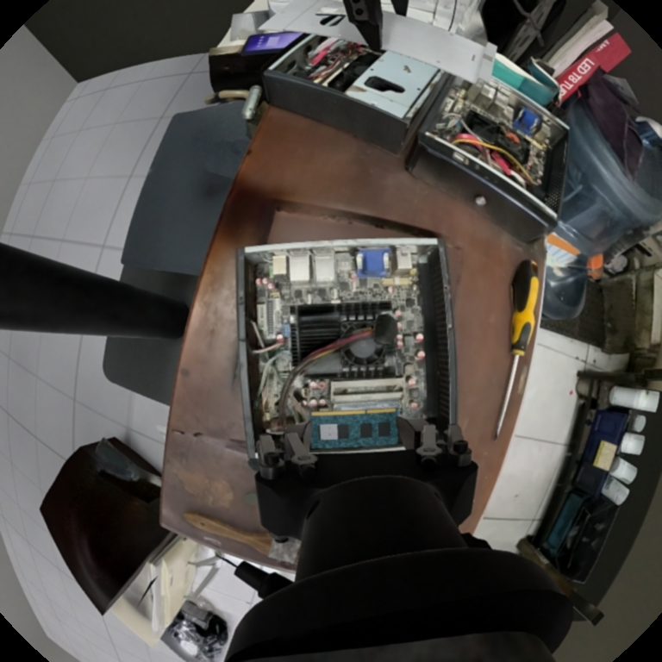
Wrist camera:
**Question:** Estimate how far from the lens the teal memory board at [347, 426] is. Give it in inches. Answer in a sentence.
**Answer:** The camera is 8.6 in from the teal memory board at [347, 426].

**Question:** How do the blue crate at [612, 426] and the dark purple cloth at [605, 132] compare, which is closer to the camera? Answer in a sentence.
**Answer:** The dark purple cloth is in front.

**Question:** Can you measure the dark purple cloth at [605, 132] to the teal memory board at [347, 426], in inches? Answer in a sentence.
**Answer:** They're about 22.7 in apart.

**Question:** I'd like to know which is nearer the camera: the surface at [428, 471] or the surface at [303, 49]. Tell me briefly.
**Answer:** The surface at [428, 471].

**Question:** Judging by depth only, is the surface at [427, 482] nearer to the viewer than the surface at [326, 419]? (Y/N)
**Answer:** Y

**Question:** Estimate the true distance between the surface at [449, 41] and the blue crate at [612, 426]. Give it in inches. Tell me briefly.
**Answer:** Estimated: 57.2 in.

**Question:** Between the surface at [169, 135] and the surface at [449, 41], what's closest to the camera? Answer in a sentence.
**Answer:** That would be the surface at [449, 41].

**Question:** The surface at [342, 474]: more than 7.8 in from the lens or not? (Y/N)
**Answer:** N

